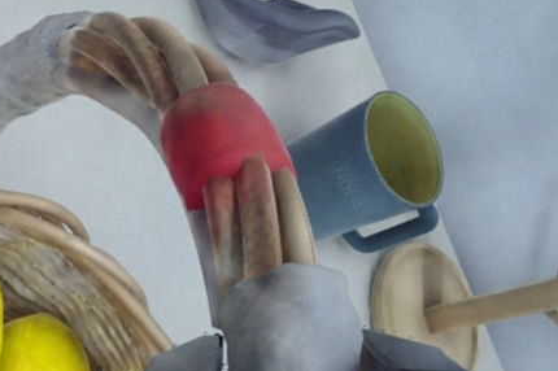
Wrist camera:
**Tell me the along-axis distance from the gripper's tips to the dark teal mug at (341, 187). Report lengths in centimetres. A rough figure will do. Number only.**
34

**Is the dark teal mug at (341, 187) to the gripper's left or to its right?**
right

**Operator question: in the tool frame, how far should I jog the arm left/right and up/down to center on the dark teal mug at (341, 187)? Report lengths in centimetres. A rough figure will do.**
right 7 / down 10

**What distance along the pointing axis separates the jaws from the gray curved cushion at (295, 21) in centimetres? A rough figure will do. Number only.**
39

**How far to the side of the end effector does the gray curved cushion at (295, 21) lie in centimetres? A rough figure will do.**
right 4

